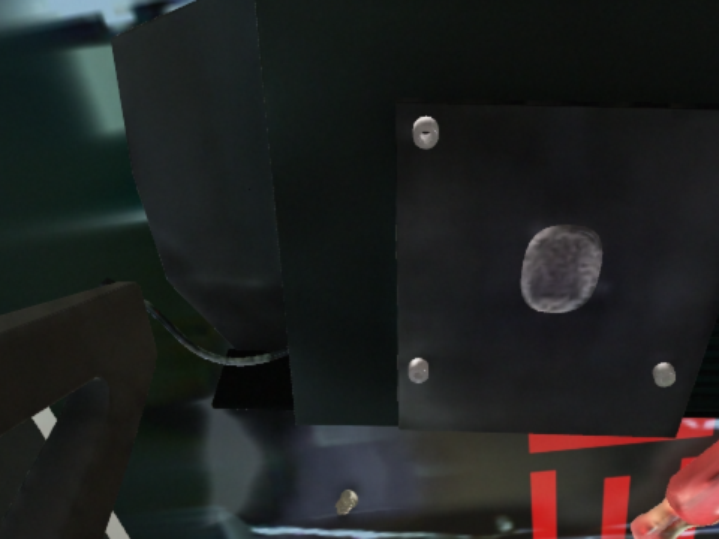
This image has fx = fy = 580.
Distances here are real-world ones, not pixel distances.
The Euclidean distance from pixel [340, 328] to pixel [99, 367] measures 4.2 cm.
The distance from the camera to pixel [340, 328] is 10.4 cm.
Judging by eye, pixel [187, 253] is 13.2 cm from the camera.
Relative to the camera, pixel [189, 247] sits at a depth of 13.1 cm.
From the viewpoint of this photo, pixel [421, 136] is 8.2 cm away.
Pixel [99, 367] is at a depth of 7.3 cm.
Measured in 3D, the distance from pixel [189, 247] to pixel [385, 252] is 5.5 cm.
